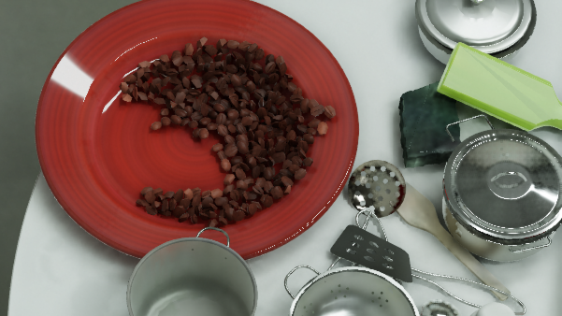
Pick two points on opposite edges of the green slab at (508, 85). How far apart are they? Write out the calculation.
Physical size ≈ 4.4 cm
Edges: (495, 116), (517, 67)
Size in the image = √((517 − 495)² + (116 − 67)²) = 54 px
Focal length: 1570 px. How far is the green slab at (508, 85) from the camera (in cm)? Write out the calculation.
Distance = focal length × physical size / size in the image = 1570 × 4.4 / 54 = 127.9 cm
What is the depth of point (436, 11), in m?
1.30
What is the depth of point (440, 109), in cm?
127.0
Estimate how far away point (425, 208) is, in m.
1.24
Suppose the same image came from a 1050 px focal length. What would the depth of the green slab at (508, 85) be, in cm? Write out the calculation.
Distance = focal length × physical size / size in the image = 1050 × 4.4 / 54 = 85.6 cm
